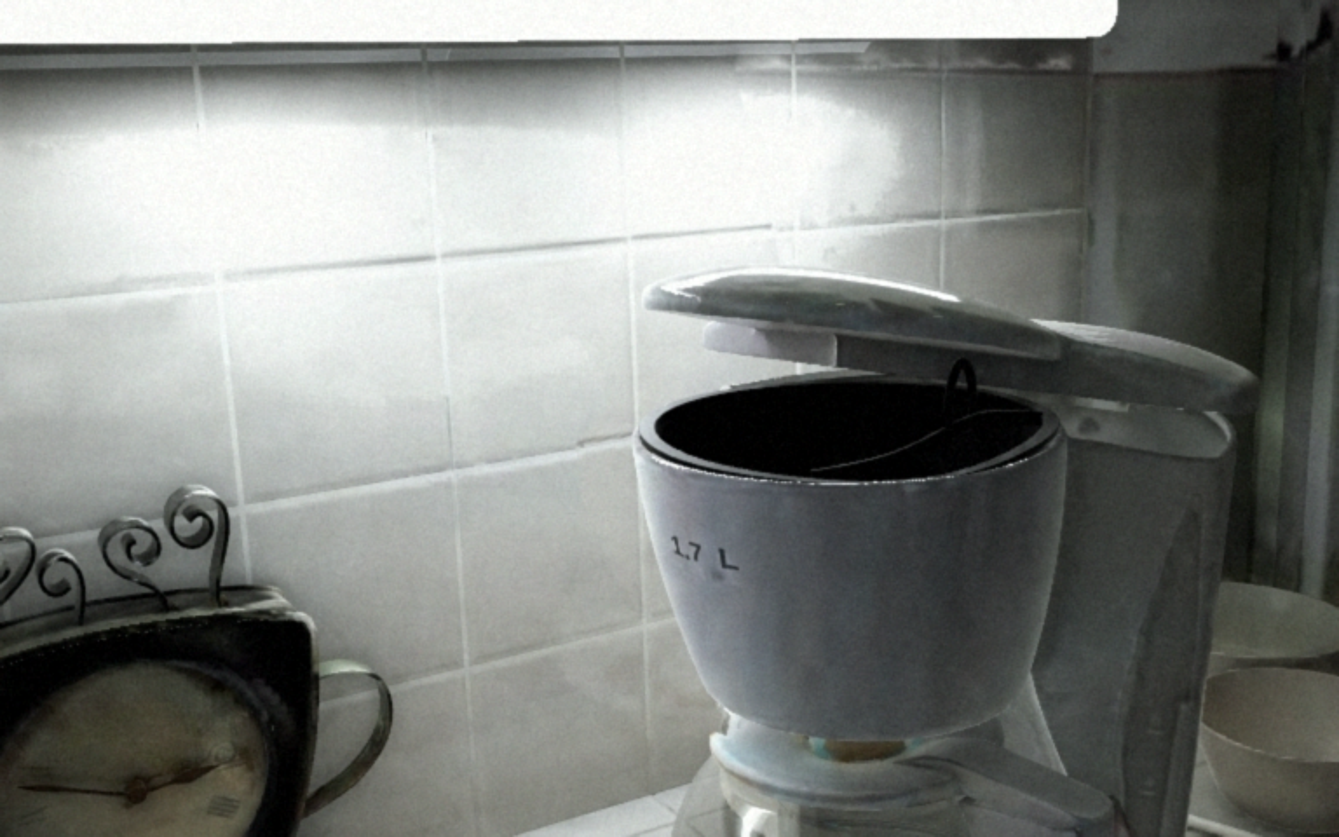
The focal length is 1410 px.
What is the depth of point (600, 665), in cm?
82.6
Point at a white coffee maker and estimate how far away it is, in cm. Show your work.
Position in the image: (1071, 614)
Opposite edges: (636, 471), (1216, 601)
Size in the image = √((1216 - 636)² + (601 - 471)²) = 594 px
Real size ≈ 19.6 cm
Distance from the camera = focal length · real size / size in the image = 1410 · 19.6 / 594 = 46.5 cm
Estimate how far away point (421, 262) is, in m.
0.729
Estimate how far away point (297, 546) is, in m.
0.724
